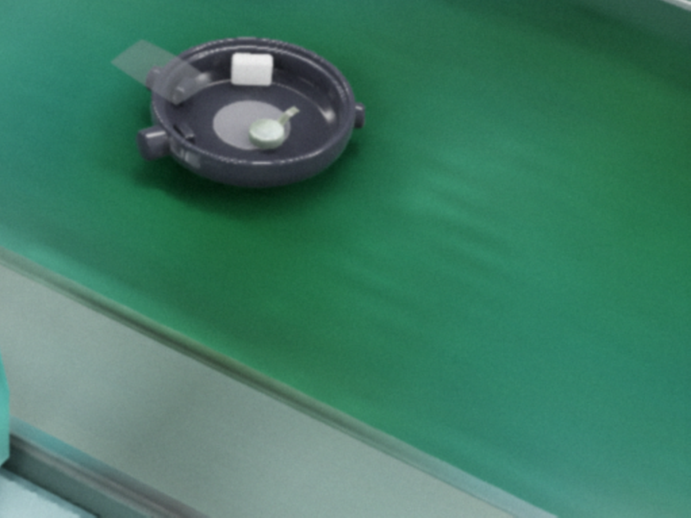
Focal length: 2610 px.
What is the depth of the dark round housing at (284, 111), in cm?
58.8
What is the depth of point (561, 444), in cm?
51.7
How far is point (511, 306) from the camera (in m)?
0.55
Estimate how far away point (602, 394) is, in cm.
52.8
